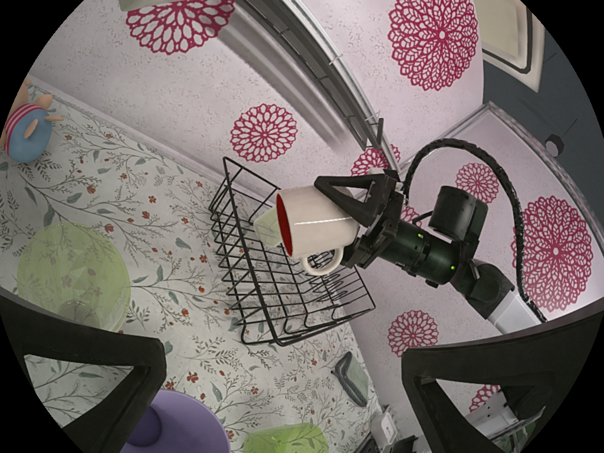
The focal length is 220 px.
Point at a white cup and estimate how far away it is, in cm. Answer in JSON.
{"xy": [299, 213], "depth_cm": 22.1}
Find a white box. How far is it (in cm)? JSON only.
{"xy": [381, 433], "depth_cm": 34.3}
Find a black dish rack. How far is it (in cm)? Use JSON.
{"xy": [276, 340], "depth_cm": 21.5}
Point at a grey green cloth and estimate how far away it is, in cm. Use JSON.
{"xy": [357, 388], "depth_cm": 42.2}
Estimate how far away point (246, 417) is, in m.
0.22
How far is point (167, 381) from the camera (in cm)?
17.7
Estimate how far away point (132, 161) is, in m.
0.31
